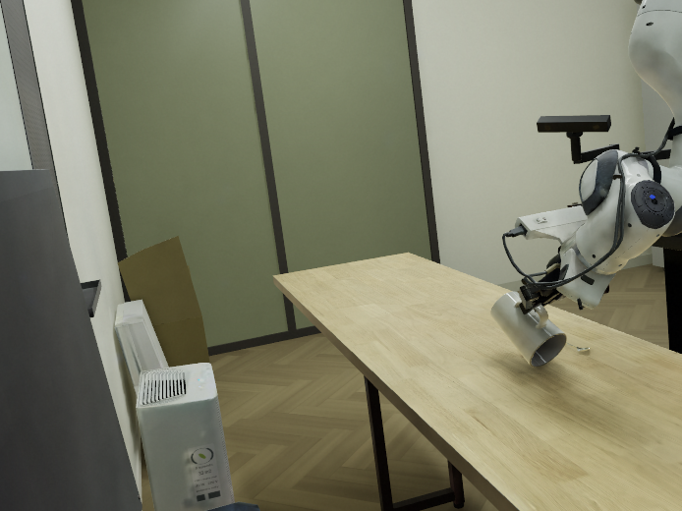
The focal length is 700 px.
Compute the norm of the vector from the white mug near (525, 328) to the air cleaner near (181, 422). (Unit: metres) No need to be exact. 1.0m or so.
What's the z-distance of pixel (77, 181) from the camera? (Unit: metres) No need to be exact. About 2.2m from the camera.
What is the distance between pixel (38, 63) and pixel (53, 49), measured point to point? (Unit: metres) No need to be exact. Roughly 0.5m in a straight line.
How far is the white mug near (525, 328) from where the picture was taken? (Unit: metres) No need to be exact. Roughly 1.3m.
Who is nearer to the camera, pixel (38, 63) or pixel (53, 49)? Pixel (38, 63) is the nearer one.
